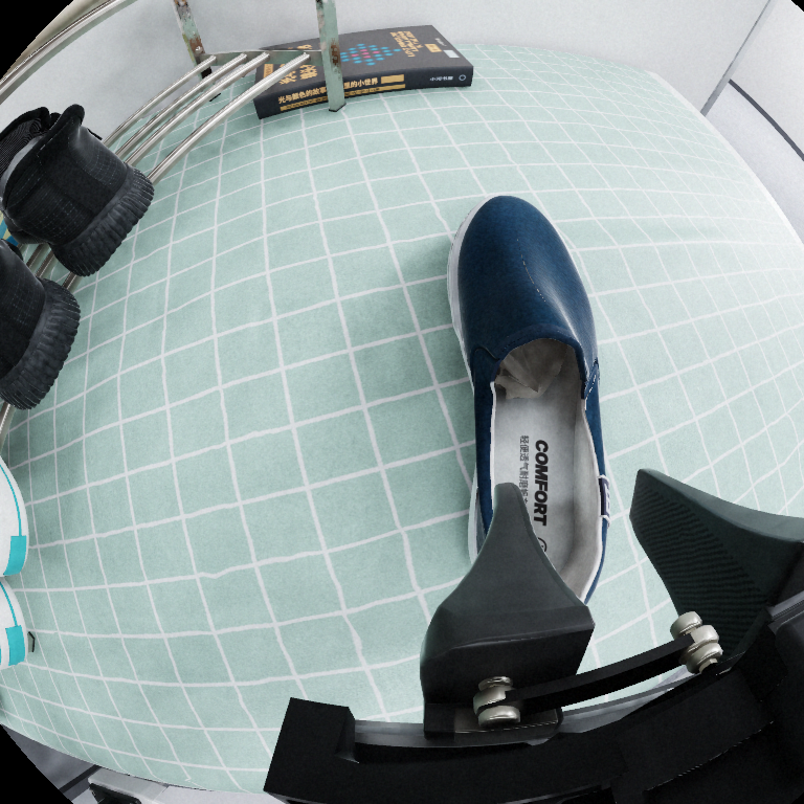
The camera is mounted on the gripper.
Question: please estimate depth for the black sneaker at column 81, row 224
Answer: 13.1 cm.

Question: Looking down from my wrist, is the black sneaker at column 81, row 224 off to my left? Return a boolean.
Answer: True

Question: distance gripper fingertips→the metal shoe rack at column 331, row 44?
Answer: 41.4 cm.

